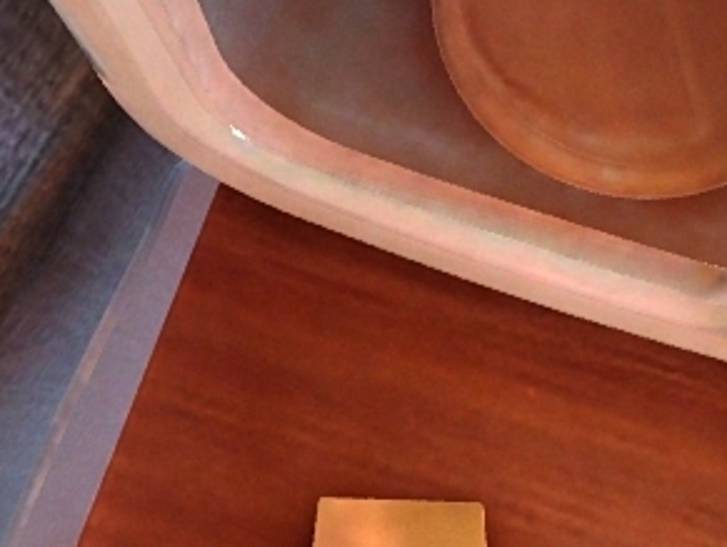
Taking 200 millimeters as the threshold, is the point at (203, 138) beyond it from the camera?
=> no
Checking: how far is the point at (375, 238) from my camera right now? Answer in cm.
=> 16.6 centimeters
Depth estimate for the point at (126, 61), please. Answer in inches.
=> 4.9 inches
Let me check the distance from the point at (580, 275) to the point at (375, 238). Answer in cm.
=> 4.6 centimeters
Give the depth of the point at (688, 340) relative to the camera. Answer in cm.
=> 15.7 centimeters
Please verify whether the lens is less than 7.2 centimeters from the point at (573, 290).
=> no
